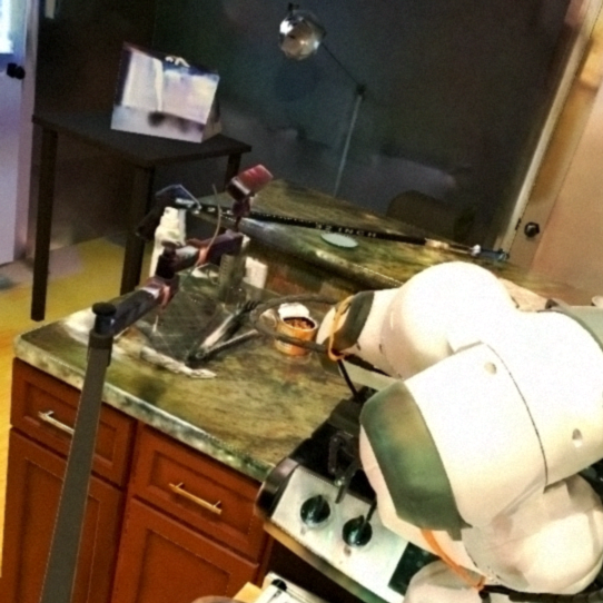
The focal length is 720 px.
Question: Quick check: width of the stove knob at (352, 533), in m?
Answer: 0.048 m.

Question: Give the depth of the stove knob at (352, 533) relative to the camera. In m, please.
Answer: 1.083 m.

